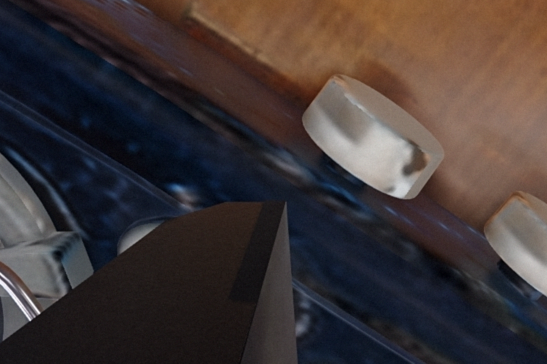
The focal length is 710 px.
how far is the spot at (346, 78) in front of gripper along the direction its pointing
0.086 meters
Which way, and how far, should the hand shift sideways to be centered on the spot at (346, 78)?
left by 0.011 meters
What's the camera's distance to the spot at (410, 230)?
0.150 meters
